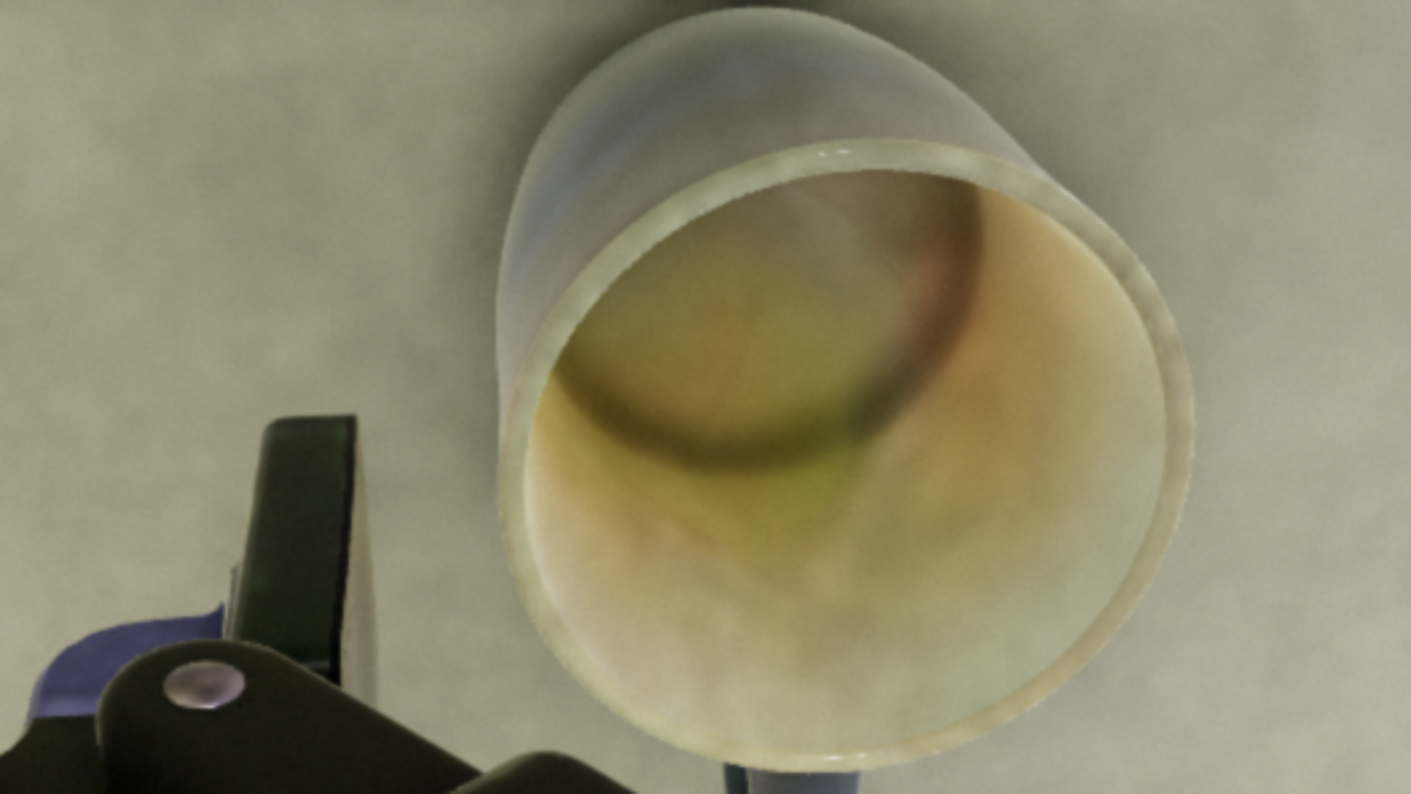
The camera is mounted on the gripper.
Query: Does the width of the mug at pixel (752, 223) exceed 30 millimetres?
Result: Yes
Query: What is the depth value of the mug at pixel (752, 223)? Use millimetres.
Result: 232
